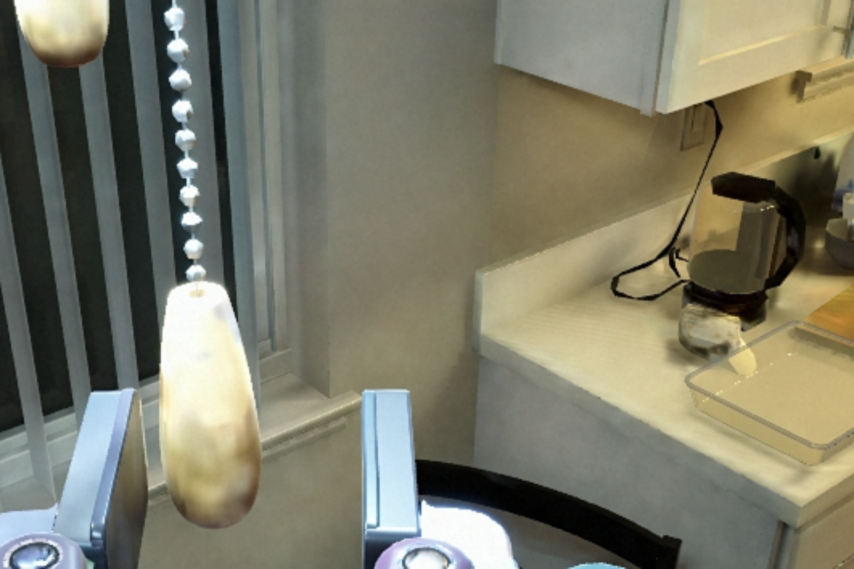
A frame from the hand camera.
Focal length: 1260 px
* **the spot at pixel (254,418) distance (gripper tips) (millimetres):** 7
